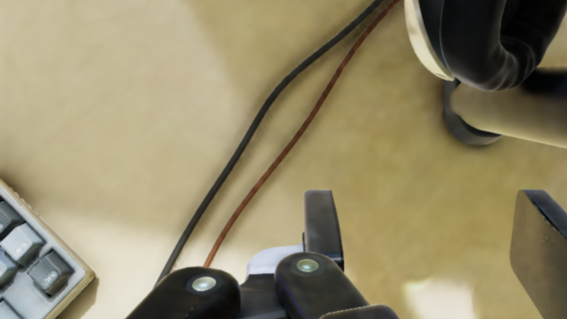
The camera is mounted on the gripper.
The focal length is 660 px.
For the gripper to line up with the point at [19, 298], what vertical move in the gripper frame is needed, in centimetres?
Down by 13.1 cm
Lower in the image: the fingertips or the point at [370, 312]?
The point at [370, 312]
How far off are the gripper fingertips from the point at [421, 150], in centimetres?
27.1 cm
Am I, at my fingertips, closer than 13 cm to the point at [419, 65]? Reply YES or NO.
NO
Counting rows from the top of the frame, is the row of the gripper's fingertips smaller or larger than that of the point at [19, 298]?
Smaller
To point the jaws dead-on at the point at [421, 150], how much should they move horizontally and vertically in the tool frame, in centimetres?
Right by 5.2 cm, down by 7.1 cm
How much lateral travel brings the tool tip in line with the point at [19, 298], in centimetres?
Left by 19.0 cm
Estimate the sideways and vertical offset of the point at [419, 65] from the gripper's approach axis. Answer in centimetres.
Right by 5.2 cm, down by 2.0 cm
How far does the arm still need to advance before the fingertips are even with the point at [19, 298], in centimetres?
17.7 cm
